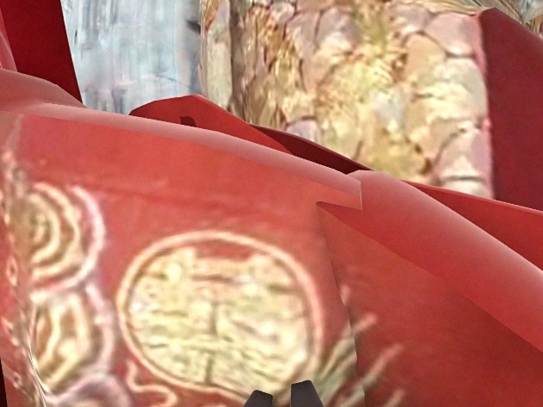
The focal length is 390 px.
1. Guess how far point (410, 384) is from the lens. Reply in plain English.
That's 2.8 in.
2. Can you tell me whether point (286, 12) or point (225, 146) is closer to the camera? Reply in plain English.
That's point (225, 146).
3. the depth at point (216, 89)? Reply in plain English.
I'd estimate 10.3 in.
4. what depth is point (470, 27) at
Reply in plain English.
Roughly 5.4 in.
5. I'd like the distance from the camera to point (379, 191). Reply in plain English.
Somewhere near 3.1 in.
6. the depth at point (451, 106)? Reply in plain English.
Roughly 5.7 in.
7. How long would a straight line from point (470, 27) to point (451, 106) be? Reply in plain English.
My estimate is 1.4 in.
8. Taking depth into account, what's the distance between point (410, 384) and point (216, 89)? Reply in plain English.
Around 9.2 in, point to point.
